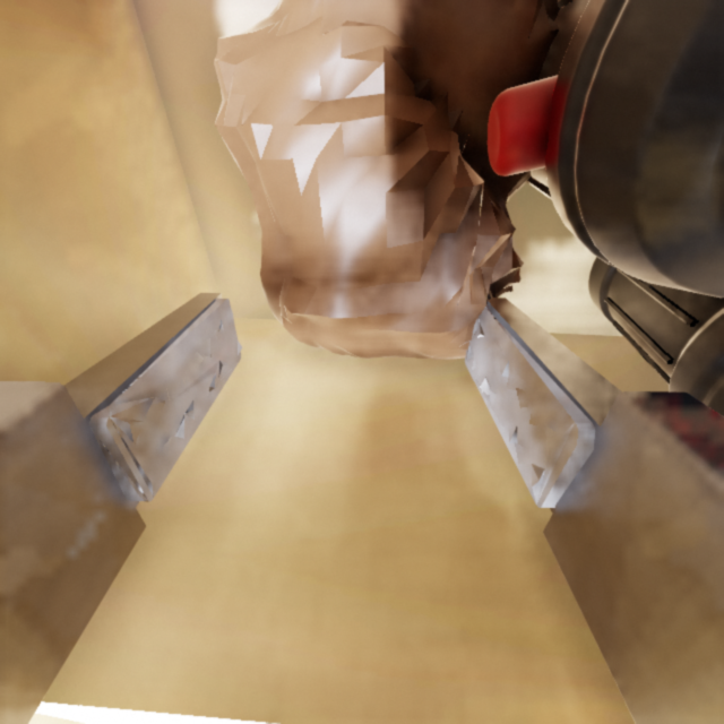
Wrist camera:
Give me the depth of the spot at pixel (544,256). 8.6cm
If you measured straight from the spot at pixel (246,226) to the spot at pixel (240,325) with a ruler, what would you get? 3.0cm
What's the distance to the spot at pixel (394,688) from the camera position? 4.0cm
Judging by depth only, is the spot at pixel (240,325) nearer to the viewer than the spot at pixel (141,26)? No
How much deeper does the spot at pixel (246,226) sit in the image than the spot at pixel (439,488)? 2.5cm
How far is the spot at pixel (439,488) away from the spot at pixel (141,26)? 10.6cm
